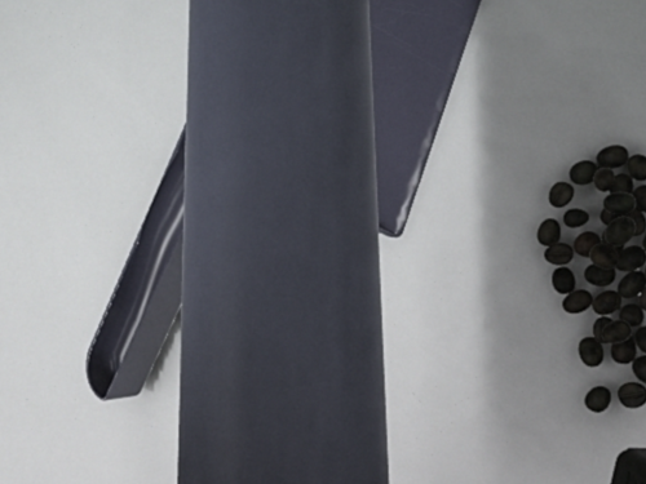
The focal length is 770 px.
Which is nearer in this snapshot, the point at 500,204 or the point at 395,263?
the point at 500,204

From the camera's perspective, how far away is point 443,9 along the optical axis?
1.040ft

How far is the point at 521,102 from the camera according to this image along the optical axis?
297 millimetres

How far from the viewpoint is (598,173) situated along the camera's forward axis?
0.892ft

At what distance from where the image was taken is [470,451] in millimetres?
296

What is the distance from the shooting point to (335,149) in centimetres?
9.8

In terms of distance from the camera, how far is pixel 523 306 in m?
0.29

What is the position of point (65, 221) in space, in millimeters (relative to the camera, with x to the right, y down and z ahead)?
(-157, -13, 454)

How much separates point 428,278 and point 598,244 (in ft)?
0.22

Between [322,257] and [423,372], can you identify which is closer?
[322,257]

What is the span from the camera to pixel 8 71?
0.50 m

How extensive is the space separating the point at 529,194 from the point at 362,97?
0.20 meters

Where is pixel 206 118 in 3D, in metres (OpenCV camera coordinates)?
(-0.015, -0.016, 0.100)

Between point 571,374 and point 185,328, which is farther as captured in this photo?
point 571,374

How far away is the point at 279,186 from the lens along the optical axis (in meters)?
0.09

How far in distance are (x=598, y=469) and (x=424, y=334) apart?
7.9cm

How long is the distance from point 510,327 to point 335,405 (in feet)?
0.70
